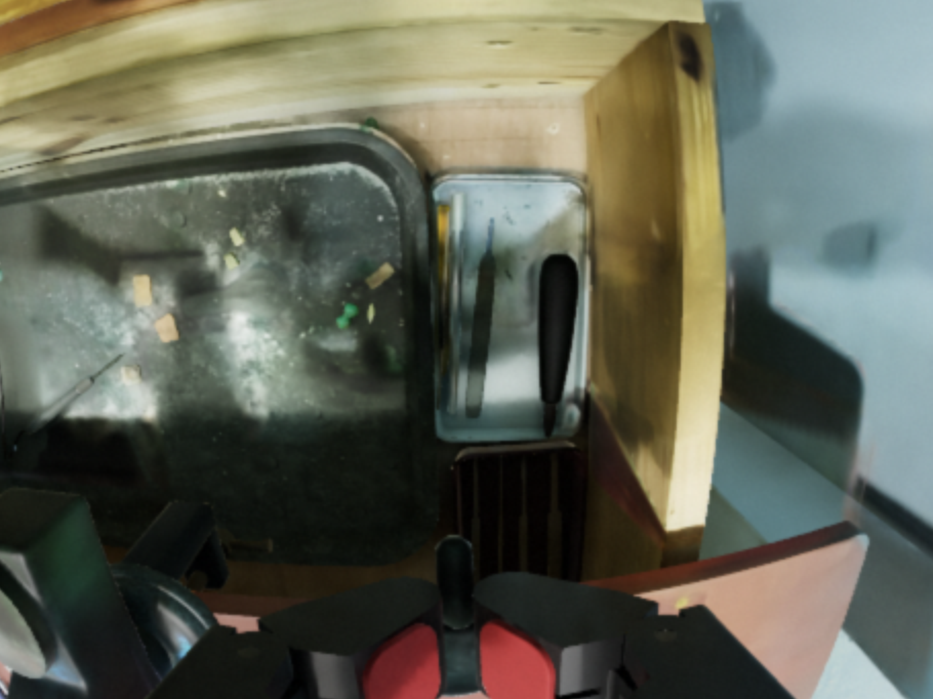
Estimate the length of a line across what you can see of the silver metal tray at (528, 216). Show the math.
Actual span ≈ 18.8 cm
Opposite edges: (509, 174), (509, 440)
Span in the image = 440 - 174 = 266 px
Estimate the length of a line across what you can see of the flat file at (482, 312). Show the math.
Actual span ≈ 14.2 cm
Opposite edges: (472, 418), (492, 217)
Span in the image = √((492 - 472)² + (418 - 217)²) = 202 px
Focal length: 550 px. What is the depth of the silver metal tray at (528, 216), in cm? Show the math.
Depth = focal length × actual span / span in the image = 550 × 18.8 / 266 = 38.9 cm
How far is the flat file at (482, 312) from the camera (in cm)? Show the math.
Depth = focal length × actual span / span in the image = 550 × 14.2 / 202 = 38.7 cm
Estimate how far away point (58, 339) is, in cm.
37.0
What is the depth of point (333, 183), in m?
0.361
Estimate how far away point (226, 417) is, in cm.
38.1
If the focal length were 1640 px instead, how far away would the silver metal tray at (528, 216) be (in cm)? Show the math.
Depth = focal length × actual span / span in the image = 1640 × 18.8 / 266 = 115.9 cm
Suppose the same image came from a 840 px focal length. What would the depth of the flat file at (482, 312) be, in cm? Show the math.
Depth = focal length × actual span / span in the image = 840 × 14.2 / 202 = 59.0 cm
